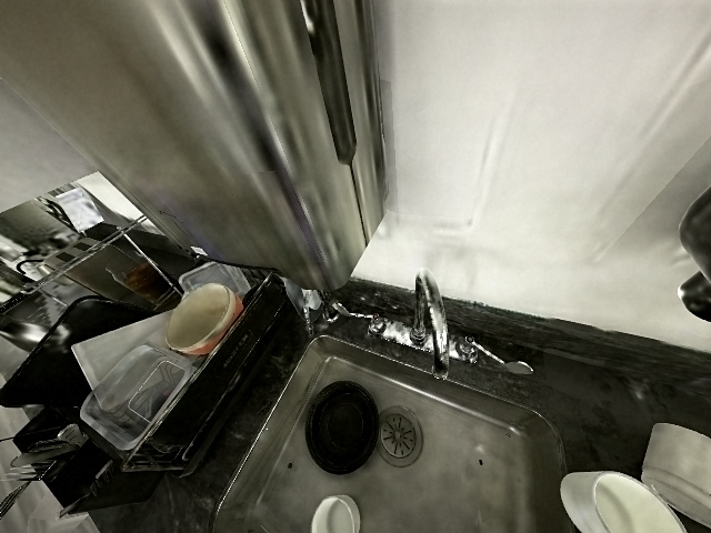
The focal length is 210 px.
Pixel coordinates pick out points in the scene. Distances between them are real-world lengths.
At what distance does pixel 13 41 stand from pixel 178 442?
1.726 feet

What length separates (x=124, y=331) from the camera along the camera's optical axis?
1.483 feet

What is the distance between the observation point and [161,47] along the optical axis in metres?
0.109

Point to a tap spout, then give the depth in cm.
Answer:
(441,358), 24.2 cm

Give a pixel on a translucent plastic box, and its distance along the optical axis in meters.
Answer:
[132, 392], 0.447 meters

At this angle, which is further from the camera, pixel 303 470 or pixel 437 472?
pixel 303 470

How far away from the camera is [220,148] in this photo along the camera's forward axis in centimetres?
14.4

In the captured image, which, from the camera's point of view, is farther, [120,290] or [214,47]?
[120,290]

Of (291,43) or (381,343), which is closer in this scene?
(291,43)

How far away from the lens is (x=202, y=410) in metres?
0.413

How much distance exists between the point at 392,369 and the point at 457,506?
269 mm

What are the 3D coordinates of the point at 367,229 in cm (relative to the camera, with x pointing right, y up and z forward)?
(1.5, 4.8, 27.8)

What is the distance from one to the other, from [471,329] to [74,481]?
30.01 inches

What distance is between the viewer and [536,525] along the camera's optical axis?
0.374m

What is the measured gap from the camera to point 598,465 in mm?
331

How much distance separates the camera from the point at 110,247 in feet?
2.602

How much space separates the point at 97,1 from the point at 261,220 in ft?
0.417

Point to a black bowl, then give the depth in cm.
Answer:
[343,442], 52.4 cm

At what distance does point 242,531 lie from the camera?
417 millimetres

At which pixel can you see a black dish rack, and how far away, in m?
[231, 362], 0.457 m

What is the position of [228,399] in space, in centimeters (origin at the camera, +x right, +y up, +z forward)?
(-29.2, -30.4, 49.0)
